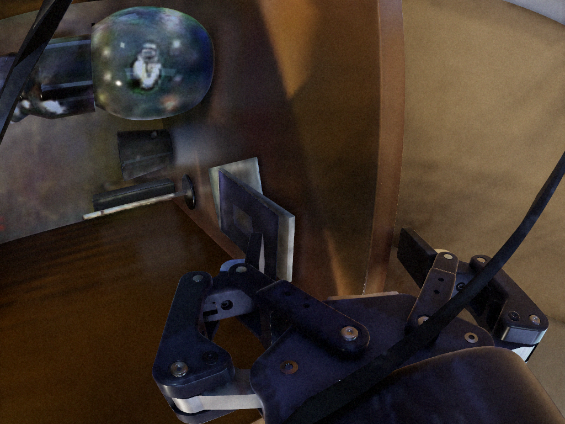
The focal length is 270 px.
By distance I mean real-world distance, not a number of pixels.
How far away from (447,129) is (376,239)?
121mm

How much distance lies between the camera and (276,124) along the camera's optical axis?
147mm

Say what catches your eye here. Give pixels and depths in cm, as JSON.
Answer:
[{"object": "small dark container", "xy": [137, 146], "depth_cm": 31.1}, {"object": "glass vase", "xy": [68, 75], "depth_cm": 12.5}, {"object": "rod stand", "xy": [188, 196], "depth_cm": 30.8}]

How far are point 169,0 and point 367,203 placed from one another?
1.216 feet

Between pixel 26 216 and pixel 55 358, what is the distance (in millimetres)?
299

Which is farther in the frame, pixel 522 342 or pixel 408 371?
pixel 522 342

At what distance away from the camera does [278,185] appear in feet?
0.522

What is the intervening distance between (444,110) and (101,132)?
41.8cm

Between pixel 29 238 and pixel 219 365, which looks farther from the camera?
pixel 29 238

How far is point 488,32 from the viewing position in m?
0.117

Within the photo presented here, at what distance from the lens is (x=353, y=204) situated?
115 mm

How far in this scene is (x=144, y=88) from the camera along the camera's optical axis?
0.503 ft

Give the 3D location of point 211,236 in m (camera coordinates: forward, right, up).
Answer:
(0.287, -0.077, -0.027)

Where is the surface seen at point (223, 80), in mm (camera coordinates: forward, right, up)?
(185, -44, 99)

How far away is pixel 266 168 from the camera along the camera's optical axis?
0.542 ft

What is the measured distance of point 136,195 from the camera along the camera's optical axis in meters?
0.346

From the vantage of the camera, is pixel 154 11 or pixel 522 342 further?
pixel 154 11

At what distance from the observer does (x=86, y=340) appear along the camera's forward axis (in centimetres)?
13.9
